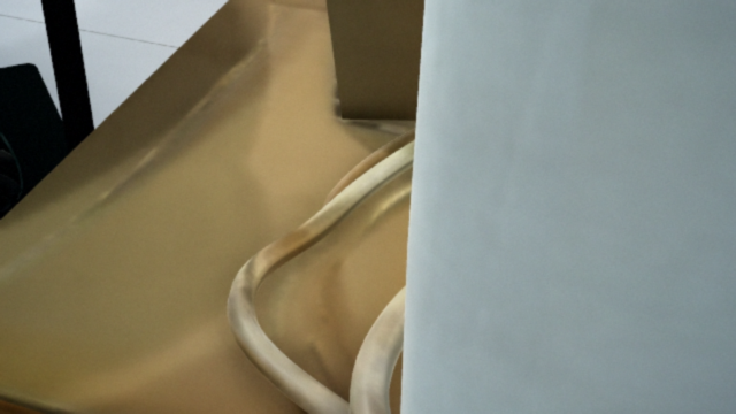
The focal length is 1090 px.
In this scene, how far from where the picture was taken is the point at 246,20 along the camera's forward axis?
15.51 inches

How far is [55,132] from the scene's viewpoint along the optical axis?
5.208ft

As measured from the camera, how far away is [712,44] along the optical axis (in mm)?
122

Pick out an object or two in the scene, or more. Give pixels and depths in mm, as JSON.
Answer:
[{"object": "cream cord", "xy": [369, 181], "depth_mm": 301}]

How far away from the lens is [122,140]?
328 mm

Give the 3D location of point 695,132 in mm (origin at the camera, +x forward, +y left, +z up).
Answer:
(128, -39, 9)

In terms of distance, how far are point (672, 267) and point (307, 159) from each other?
191 millimetres

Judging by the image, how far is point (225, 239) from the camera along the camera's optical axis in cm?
28.9

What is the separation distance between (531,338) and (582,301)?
0.034 ft

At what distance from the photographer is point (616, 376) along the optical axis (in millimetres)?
152

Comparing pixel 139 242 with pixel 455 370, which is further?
pixel 139 242

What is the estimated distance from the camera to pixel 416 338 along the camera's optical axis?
17.0cm

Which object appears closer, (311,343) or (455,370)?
(455,370)

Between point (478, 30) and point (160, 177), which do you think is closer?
point (478, 30)

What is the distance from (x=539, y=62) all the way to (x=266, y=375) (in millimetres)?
125

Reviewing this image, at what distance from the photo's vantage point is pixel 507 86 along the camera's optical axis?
13.4 cm

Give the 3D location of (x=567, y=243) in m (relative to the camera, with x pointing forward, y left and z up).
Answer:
(0.143, -0.026, -0.005)

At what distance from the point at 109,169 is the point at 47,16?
0.126 metres
